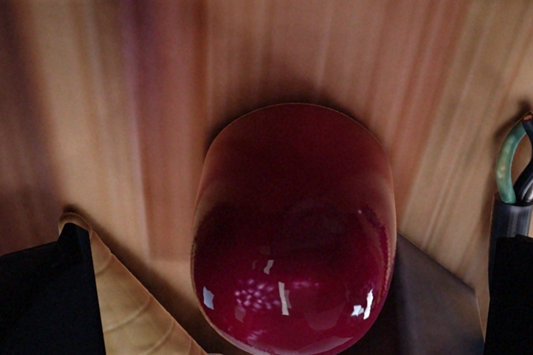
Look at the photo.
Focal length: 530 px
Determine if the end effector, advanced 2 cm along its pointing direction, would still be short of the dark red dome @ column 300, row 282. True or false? False
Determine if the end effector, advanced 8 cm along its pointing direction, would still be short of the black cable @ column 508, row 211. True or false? False
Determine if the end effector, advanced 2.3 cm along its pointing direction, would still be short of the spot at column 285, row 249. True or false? False
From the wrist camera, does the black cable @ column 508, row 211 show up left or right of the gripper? right
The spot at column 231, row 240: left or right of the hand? left
